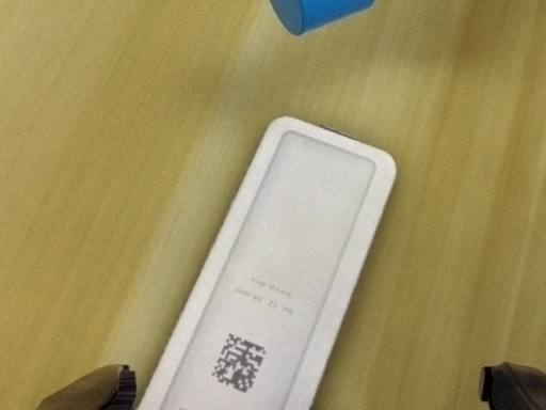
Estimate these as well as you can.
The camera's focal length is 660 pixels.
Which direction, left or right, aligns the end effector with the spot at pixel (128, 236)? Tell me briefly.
From what I can see, left.

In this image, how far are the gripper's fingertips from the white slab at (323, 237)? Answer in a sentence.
I'd put it at 11.1 centimetres.

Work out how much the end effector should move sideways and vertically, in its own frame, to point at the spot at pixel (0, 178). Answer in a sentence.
Go 10.4 centimetres left and 2.6 centimetres down.

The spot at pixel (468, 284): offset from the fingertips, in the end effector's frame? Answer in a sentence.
Move the gripper 5.9 centimetres right, 5.3 centimetres down and 10.5 centimetres forward.

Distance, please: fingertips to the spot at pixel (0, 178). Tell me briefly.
About 17.0 centimetres from the spot at pixel (0, 178).

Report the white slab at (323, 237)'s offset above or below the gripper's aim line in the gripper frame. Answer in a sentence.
Shift 3.5 centimetres down.

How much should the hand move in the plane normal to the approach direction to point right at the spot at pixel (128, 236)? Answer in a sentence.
To line the gripper up with the spot at pixel (128, 236) in its own frame, it should move 5.7 centimetres left and 4.1 centimetres down.

